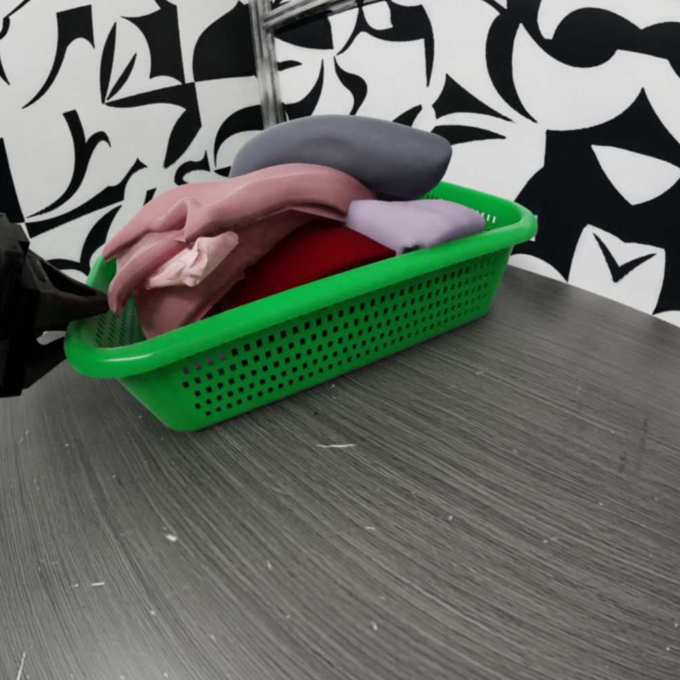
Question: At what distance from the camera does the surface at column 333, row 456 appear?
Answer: It's about 0.215 m away.

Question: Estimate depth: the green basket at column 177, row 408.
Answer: Roughly 0.208 m from the viewpoint.

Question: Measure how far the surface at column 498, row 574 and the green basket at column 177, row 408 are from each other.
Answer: I'd say 0.206 m.

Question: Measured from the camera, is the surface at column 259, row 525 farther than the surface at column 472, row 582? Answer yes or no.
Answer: Yes.

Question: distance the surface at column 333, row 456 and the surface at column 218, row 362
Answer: Just about 0.090 m.

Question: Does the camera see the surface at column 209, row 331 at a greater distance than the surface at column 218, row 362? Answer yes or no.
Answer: No.

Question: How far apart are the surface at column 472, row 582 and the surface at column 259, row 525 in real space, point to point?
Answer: About 0.116 m apart.

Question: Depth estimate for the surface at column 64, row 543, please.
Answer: That's 0.159 m.

